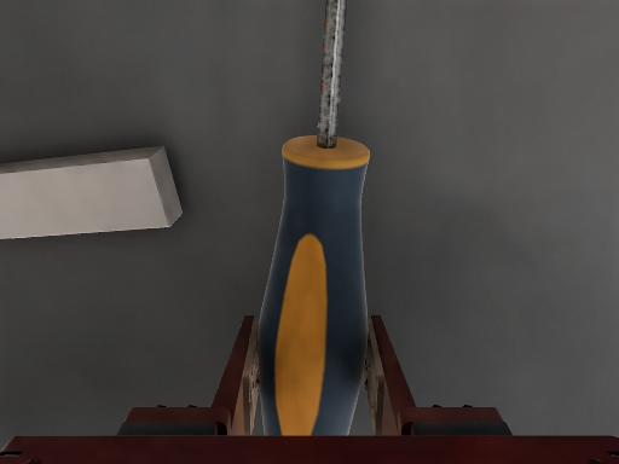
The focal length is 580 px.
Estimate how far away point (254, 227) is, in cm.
23.7
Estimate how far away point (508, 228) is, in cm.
21.7
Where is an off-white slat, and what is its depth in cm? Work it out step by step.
Location: (71, 192)
Edge pixels: (86, 154), (91, 232)
Span in pixels = sqrt((91 - 86)**2 + (232 - 154)**2) = 78 px
True span ~ 3.2 cm
Depth = focal length * true span / span in pixels = 580 * 3.2 / 78 = 23.8 cm
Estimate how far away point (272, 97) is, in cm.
21.1
